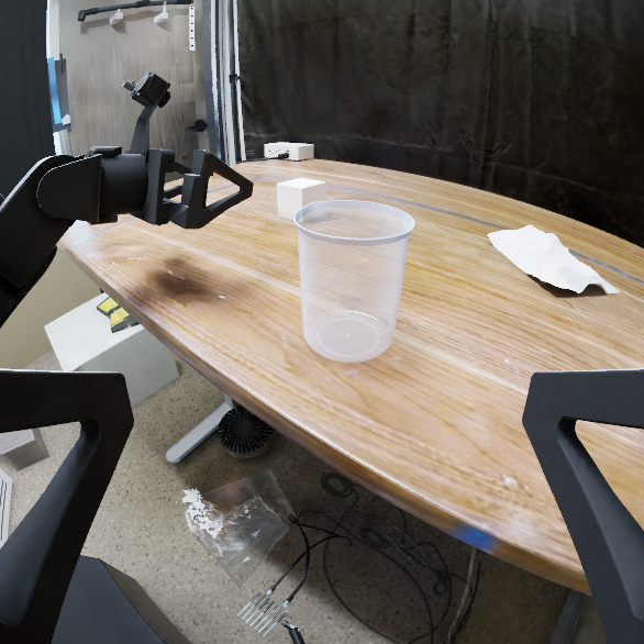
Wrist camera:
| the clear measuring cup @ 363,257 observed depth (cm) | 18.5 |
| depth at the white power outlet box @ 284,154 (cm) | 89.5 |
| pixel 410,242 depth estimate (cm) | 41.8 |
| pixel 235,603 compared to the white tissue @ 553,263, nearer | white tissue @ 553,263 |
| depth reading for pixel 269,447 (cm) | 115.0 |
| pixel 532,463 z-depth (cm) | 16.5 |
| pixel 257,308 z distance from camera (cm) | 29.5 |
